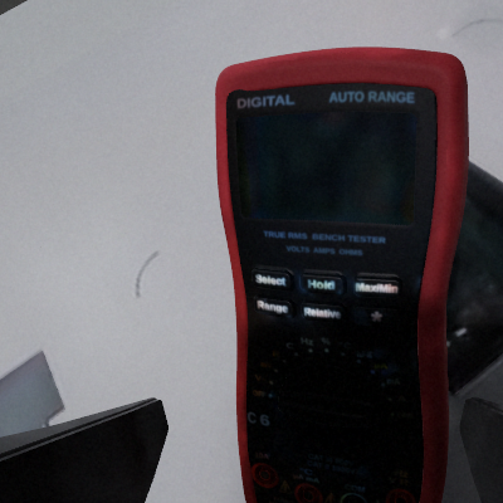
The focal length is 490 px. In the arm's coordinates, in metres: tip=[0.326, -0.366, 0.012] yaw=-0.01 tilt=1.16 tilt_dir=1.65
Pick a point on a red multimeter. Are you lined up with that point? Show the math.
Red multimeter: at (315, 364)
Going straight down, the gripper lands at: (351, 458)
Error right in the picture ≈ -0.007 m
Error up in the picture ≈ 0.025 m
Picture right, in the arm's axes = (cos(yaw), sin(yaw)) = (cos(-0.01), sin(-0.01)) = (1.000, -0.010)
Picture up, in the arm's axes = (-sin(yaw), cos(yaw)) = (0.010, 1.000)
Move = error right × picture right + error up × picture up = -0.007 × (1.000, -0.010) + 0.025 × (0.010, 1.000) = (-0.007, 0.025) m
Goal = tip + move = (0.326, -0.366) + (-0.007, 0.025) = (0.319, -0.341) m
Length of the move = √((-0.007)² + 0.025²) = 0.026 m
Lined up (within 0.02 m)? 0.026 ≥ 0.02, so no
